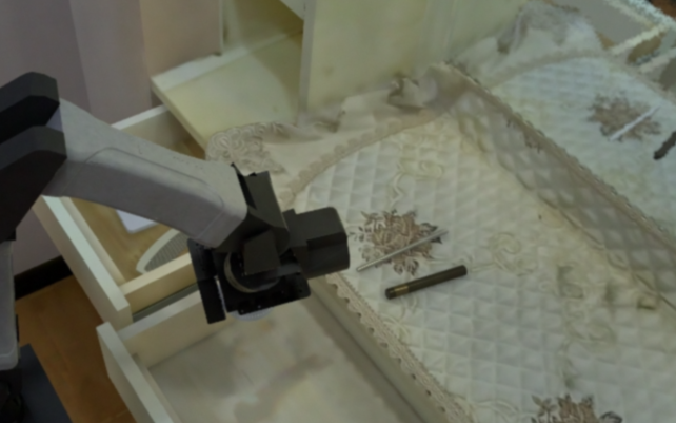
Tell me the distance from the camera to the spot at pixel x=166, y=290.
A) 108 cm B) 158 cm C) 50 cm D) 73 cm
A
Given the spot at pixel x=309, y=178 and the spot at pixel x=3, y=338, return the one closer to the camera.
A) the spot at pixel x=309, y=178 B) the spot at pixel x=3, y=338
B
Nearer to camera: the spot at pixel x=384, y=376, or the spot at pixel x=59, y=101?
A) the spot at pixel x=384, y=376 B) the spot at pixel x=59, y=101
B
Range to the spot at pixel x=543, y=89?
A) 304 cm B) 108 cm C) 181 cm D) 512 cm
B
What's the depth to the spot at pixel x=240, y=357?
A) 187 cm B) 108 cm C) 63 cm D) 324 cm
B
